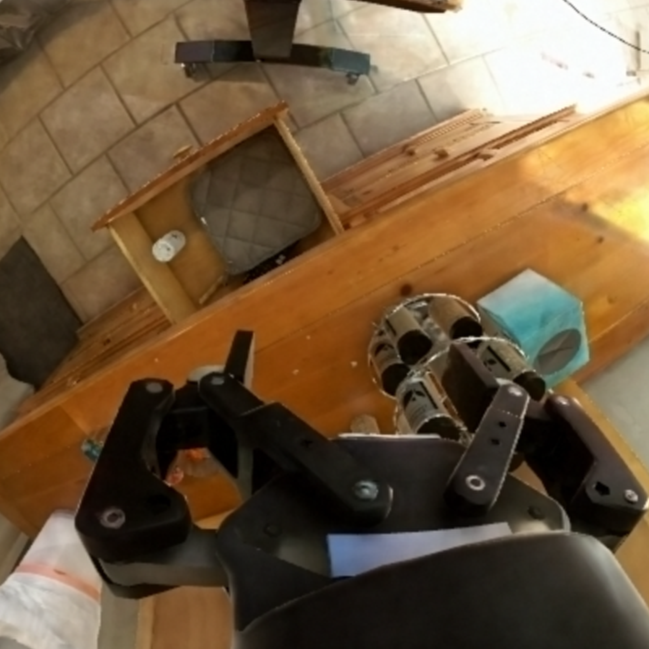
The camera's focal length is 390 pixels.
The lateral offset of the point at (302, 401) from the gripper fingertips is 7 millimeters left.
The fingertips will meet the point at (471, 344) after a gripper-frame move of 200 millimeters right, 125 millimeters down and 252 millimeters forward.
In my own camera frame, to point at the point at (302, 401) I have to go down.
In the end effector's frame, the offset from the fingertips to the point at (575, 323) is 352 millimeters right, 89 millimeters down and 235 millimeters forward.
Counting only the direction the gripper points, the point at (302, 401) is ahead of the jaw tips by 353 millimeters.
